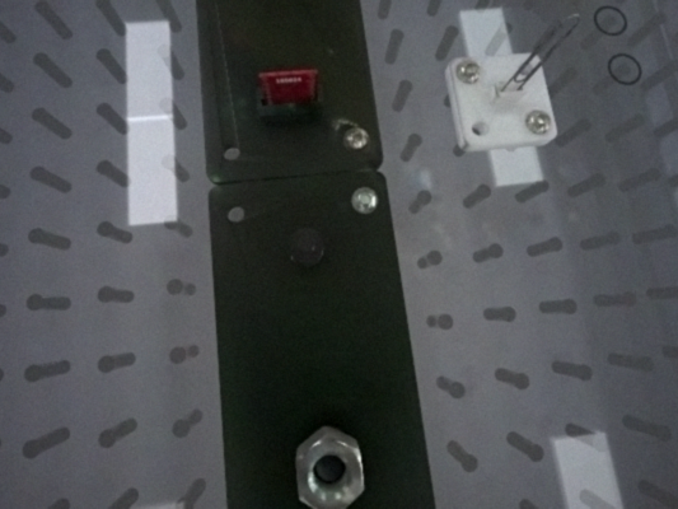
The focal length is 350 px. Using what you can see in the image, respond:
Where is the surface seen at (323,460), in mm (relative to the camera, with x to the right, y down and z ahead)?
(-5, 62, 106)

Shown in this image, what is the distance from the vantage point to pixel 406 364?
12.7 cm

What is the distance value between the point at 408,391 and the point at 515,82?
0.125 m

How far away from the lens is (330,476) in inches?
4.14

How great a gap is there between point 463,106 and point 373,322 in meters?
0.095

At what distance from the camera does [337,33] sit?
5.83 inches

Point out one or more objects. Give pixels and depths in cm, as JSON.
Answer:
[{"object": "small white square plate", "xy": [514, 112], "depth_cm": 14.5}, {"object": "metal hex nut", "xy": [349, 482], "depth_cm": 10.0}]

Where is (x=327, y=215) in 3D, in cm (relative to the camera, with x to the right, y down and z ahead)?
(-0.4, -1.5, 13.5)

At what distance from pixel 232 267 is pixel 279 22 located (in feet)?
0.348

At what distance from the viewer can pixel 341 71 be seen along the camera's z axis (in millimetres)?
145

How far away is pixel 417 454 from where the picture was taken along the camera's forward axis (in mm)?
122

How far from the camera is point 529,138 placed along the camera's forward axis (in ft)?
0.469

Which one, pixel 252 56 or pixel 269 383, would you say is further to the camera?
pixel 252 56

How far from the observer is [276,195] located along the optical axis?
0.442 ft

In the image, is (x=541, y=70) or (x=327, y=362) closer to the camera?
(x=327, y=362)

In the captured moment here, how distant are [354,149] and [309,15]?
64 mm

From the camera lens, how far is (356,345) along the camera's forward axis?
0.127 metres

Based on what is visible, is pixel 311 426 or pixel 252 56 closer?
pixel 311 426
